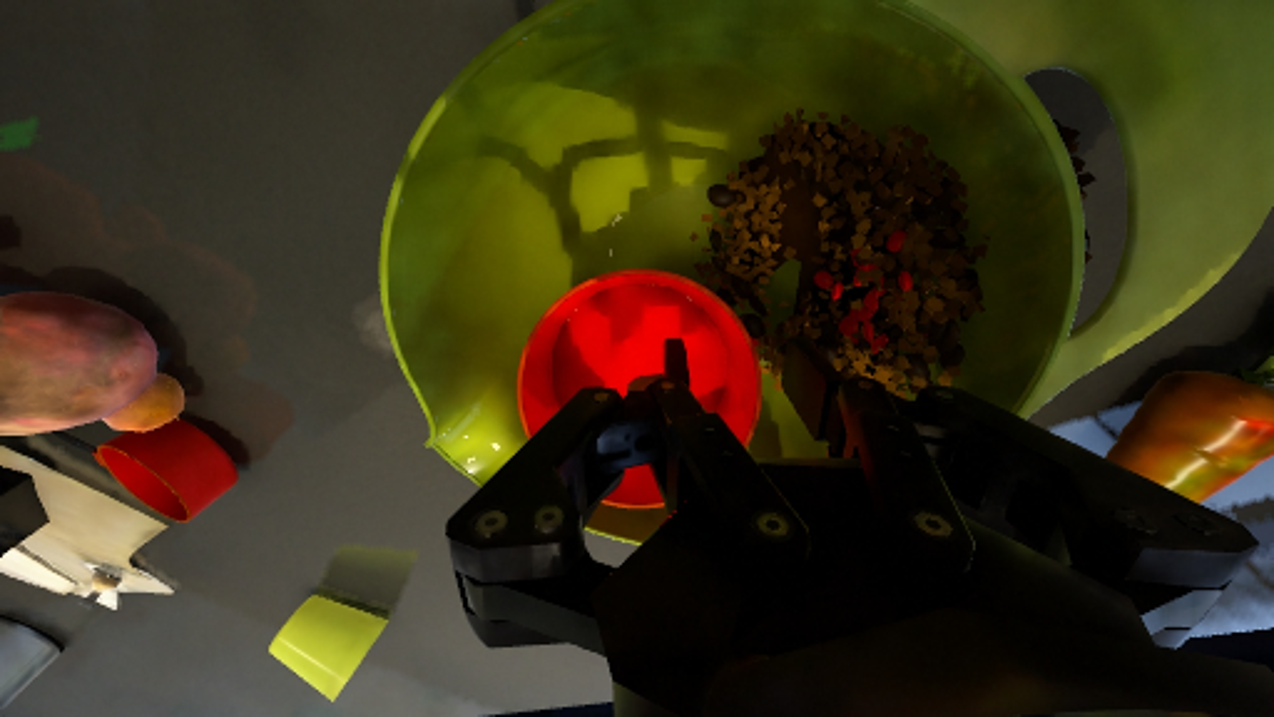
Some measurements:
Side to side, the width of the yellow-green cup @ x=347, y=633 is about 8.2 centimetres.
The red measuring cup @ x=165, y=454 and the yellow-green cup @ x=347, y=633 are 26.8 centimetres apart.
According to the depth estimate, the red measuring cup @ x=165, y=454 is 28.9 centimetres from the camera.
